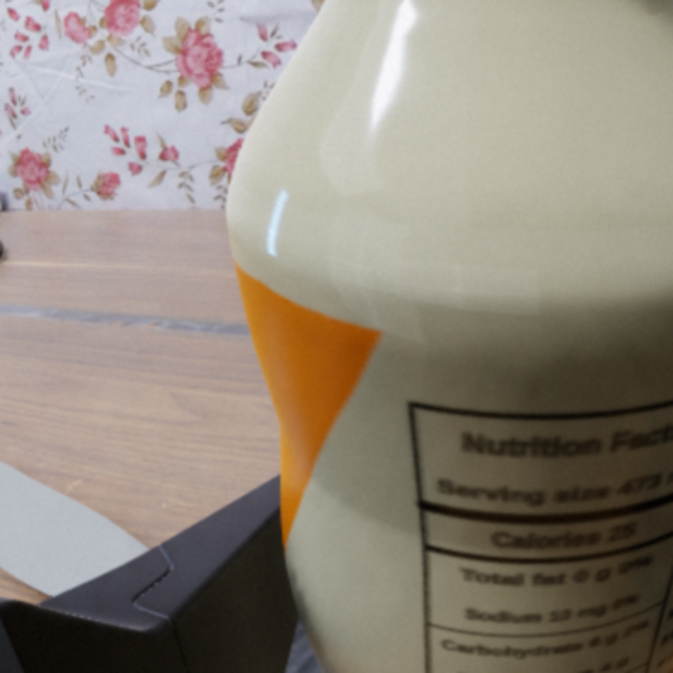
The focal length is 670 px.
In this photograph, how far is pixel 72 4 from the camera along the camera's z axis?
0.661m

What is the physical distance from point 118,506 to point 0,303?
12.63 inches

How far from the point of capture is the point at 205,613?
6.6 cm

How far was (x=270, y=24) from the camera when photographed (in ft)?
2.021

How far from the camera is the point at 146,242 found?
63.7 cm

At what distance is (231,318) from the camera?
1.521 ft

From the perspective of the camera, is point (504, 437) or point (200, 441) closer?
point (504, 437)

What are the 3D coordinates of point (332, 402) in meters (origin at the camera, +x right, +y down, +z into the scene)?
(0.000, 0.006, 0.056)

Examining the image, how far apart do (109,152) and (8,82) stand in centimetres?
18.1

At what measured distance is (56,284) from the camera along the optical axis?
0.556 metres

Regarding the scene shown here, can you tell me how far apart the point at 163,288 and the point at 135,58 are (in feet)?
1.022

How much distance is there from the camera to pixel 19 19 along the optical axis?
687 millimetres

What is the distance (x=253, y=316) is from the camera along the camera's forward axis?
0.064 metres

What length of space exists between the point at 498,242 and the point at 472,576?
0.032 m

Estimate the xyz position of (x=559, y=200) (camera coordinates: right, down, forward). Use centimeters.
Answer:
(1.5, -0.9, 4.2)

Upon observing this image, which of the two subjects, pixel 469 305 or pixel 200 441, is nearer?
pixel 469 305
